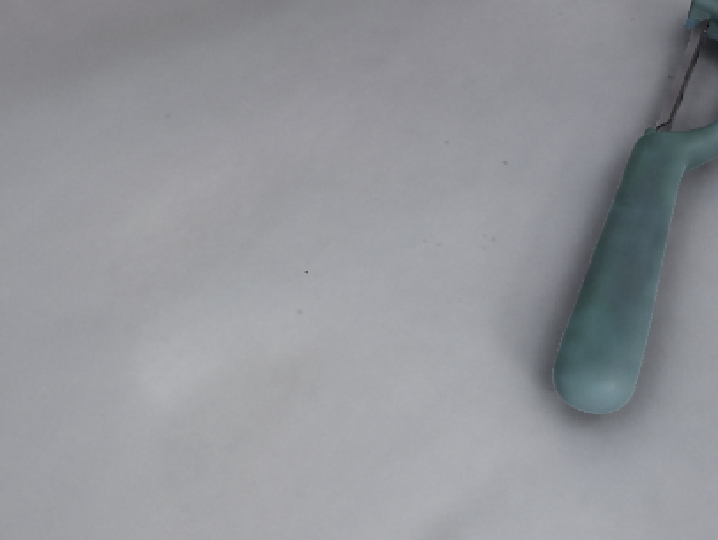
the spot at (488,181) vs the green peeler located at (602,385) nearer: the green peeler located at (602,385)
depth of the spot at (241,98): 17.9 inches
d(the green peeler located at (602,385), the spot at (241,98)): 7.8 inches
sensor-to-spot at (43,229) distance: 17.4 inches
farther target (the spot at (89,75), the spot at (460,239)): the spot at (89,75)
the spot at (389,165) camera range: 16.4 inches
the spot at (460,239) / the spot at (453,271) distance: 0.5 inches
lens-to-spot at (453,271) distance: 15.1 inches
